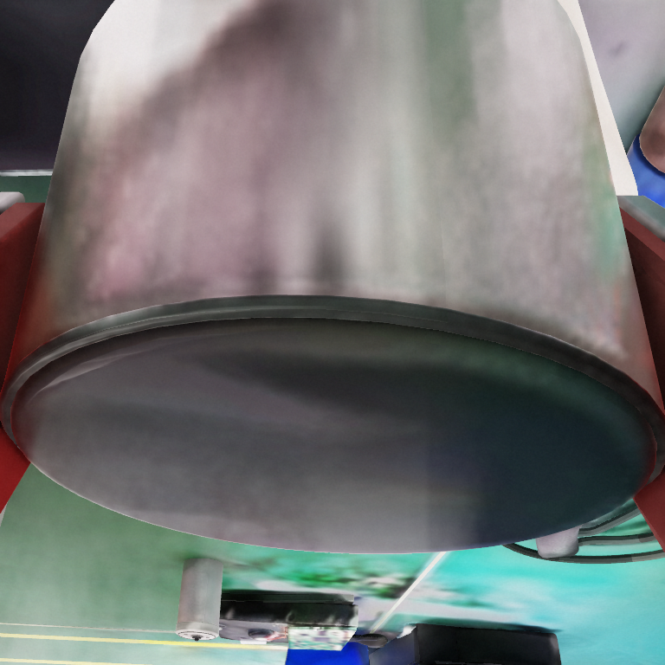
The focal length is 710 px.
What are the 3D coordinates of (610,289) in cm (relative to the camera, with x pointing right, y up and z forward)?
(1.9, 0.3, 5.0)

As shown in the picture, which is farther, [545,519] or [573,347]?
[545,519]

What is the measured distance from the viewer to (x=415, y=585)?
26.80 inches

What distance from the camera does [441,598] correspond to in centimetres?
71.7

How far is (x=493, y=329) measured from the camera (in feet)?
0.140

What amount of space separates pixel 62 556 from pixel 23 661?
20.37 inches

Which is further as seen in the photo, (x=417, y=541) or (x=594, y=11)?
(x=594, y=11)

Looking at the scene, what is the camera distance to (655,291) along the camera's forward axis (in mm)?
59

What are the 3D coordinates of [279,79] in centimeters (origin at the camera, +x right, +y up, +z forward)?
(-0.4, 1.8, 5.1)

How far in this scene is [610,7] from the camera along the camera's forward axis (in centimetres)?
20.5

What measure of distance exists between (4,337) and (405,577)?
2.126ft

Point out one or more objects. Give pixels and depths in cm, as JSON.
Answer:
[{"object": "dark grey cord", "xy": [587, 539], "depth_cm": 55.6}, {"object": "hard drive", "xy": [321, 630], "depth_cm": 70.0}, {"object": "cylinder", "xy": [192, 612], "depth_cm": 59.4}]

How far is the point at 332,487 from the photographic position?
6.3 centimetres

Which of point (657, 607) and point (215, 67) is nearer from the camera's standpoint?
point (215, 67)

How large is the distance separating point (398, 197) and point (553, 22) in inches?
1.14

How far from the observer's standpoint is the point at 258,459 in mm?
59

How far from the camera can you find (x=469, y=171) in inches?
1.89

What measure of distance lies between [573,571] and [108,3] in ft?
1.979
